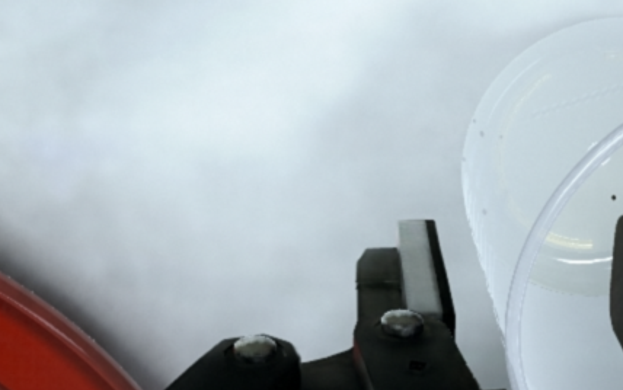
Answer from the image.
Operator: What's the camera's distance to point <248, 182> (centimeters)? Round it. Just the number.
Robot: 24
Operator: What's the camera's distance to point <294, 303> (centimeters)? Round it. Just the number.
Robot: 25
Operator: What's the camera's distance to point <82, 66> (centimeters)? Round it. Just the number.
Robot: 22
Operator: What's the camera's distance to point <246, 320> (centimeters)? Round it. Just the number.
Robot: 25
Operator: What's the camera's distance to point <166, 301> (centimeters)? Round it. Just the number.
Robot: 25
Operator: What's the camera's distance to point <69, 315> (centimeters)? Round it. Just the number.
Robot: 25
